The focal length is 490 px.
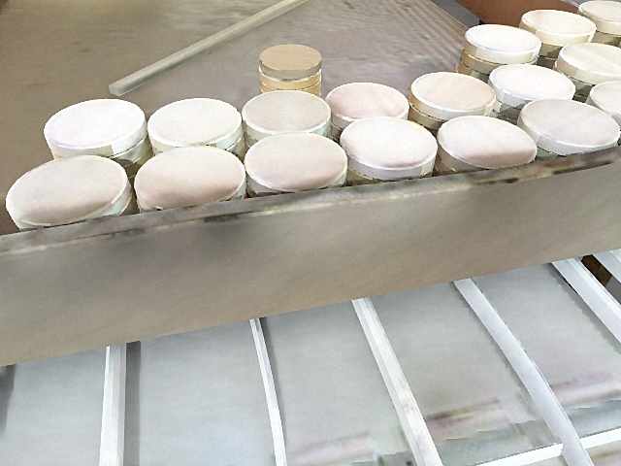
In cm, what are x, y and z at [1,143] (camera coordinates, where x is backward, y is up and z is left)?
(-25.9, 4.8, 16.5)

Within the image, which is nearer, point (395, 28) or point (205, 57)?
point (205, 57)

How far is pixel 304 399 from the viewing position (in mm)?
181

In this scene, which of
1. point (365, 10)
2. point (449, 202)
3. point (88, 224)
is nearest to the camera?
point (88, 224)

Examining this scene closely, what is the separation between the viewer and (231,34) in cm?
36.3

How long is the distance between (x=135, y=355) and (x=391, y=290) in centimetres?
10.6

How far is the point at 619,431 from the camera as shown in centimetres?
16.5

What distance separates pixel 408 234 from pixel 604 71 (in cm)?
12.0

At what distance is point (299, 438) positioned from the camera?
170mm

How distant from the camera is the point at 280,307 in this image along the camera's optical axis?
0.592 ft

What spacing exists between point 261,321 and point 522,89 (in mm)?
146

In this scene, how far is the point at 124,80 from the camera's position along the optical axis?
0.992 feet

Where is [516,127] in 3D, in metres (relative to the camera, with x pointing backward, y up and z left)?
(-0.181, 0.039, -0.077)

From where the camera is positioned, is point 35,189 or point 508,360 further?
point 508,360

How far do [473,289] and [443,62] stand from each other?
203mm

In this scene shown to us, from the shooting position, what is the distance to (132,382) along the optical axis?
0.609ft

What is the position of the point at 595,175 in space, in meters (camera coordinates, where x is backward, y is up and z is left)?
(-0.165, 0.020, -0.097)

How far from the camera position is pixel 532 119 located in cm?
18.0

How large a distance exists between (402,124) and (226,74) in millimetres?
179

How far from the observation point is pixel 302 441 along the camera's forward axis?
16.9cm

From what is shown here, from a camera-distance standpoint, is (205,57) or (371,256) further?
(205,57)

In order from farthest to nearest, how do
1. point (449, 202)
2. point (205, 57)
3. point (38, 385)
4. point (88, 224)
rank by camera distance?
point (205, 57) → point (38, 385) → point (449, 202) → point (88, 224)

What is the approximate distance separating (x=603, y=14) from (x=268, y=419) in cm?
25.2
